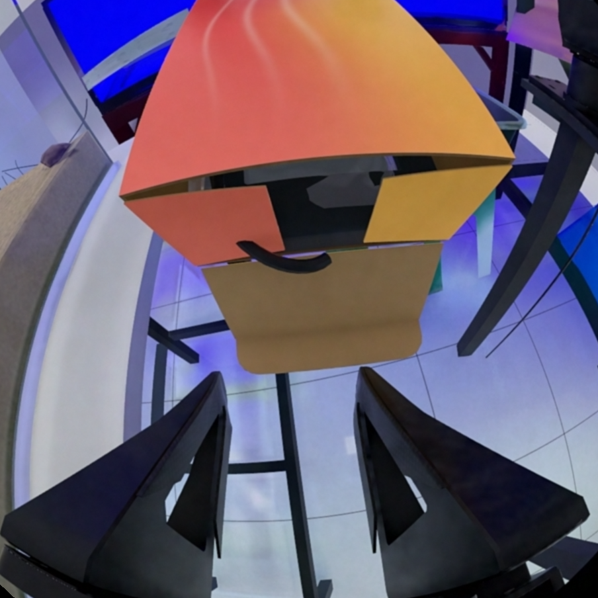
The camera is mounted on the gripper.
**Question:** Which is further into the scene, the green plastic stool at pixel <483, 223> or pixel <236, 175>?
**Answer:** I'd go with the green plastic stool at pixel <483, 223>.

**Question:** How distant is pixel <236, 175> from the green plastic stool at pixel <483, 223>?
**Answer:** 79.8 centimeters or so.

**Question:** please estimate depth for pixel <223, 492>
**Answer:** The depth is 7.6 centimeters.

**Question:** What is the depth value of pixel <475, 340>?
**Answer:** 66.5 centimeters from the camera.

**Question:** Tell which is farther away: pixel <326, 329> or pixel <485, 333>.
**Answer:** Looks like pixel <485, 333>.

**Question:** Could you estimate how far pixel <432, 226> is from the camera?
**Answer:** About 6.7 centimeters.

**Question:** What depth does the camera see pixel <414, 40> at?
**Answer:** The camera is 5.0 centimeters from pixel <414, 40>.

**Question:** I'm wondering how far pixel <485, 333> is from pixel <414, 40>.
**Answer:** They're about 74.6 centimeters apart.

